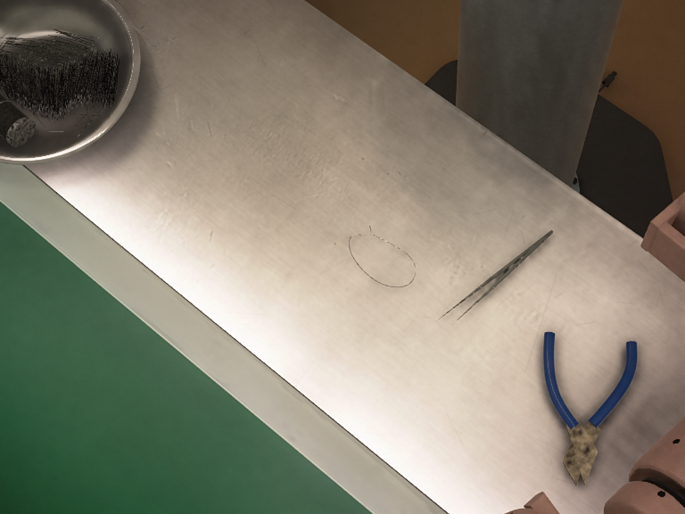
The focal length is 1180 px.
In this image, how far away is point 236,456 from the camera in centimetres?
99.5

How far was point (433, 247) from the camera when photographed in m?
1.045

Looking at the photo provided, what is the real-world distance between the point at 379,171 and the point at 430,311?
0.141m

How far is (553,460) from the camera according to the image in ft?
3.192

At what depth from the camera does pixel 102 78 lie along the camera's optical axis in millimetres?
1119

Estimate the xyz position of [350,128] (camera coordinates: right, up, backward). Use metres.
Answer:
(0.007, 0.119, -1.091)

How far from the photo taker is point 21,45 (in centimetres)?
114.3

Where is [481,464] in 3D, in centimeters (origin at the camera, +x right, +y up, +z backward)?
(11.5, -17.2, -97.6)

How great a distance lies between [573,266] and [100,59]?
0.484m

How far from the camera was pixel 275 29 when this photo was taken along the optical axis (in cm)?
113.3

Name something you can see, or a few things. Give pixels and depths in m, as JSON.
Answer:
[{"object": "blue handled wire cutters", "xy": [573, 457], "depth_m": 0.965}]

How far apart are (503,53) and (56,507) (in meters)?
0.658

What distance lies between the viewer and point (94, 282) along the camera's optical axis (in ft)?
3.471

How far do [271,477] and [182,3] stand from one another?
47.2 cm

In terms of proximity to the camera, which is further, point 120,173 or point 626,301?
point 120,173

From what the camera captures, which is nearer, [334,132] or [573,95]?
[334,132]

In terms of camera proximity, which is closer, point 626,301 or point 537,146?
point 626,301

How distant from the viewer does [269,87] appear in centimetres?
111.2
